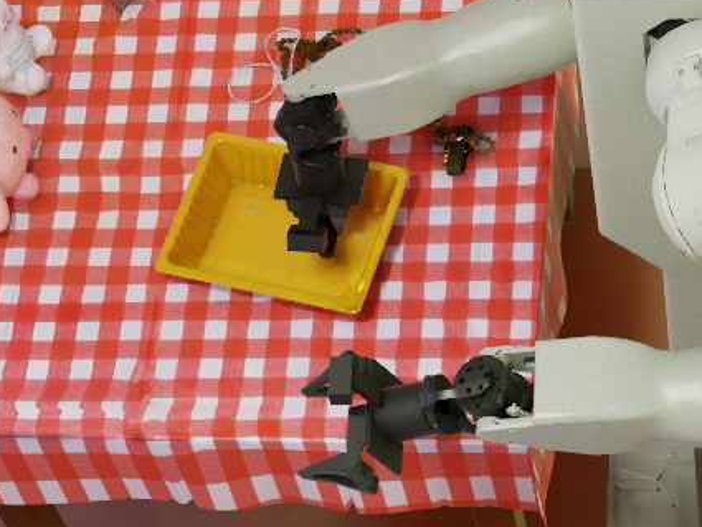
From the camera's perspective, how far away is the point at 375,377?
262.2 cm

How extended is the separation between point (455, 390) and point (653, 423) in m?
0.20

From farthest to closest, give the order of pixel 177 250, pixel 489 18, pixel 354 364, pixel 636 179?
pixel 177 250, pixel 489 18, pixel 354 364, pixel 636 179

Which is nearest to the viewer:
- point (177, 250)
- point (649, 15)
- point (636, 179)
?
point (649, 15)

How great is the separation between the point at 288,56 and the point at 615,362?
0.89 meters

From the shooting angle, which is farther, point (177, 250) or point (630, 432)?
point (177, 250)

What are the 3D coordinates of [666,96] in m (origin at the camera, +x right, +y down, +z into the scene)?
(0.275, -0.145, 2.262)

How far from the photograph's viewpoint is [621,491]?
3450 millimetres

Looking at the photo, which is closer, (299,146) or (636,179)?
(636,179)

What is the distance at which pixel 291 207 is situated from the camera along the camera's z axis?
301.1cm

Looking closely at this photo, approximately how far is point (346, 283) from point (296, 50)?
34.8cm

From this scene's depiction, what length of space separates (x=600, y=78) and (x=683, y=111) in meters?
0.12

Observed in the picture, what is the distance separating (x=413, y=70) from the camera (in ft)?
9.31

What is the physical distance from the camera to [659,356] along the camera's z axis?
8.316 feet

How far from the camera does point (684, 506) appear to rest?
3.43 m

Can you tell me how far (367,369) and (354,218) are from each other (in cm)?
50.0

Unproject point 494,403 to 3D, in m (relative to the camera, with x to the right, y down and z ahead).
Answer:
(0.140, 0.137, 2.525)

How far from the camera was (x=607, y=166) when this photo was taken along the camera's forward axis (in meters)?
2.46

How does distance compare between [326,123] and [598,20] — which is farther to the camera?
[326,123]

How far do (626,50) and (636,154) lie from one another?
17.4 cm

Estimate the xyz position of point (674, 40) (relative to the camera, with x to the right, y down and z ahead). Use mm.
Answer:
(281, -194, 2254)

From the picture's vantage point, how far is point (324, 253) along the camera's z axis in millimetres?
3060

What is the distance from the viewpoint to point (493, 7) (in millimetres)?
2844
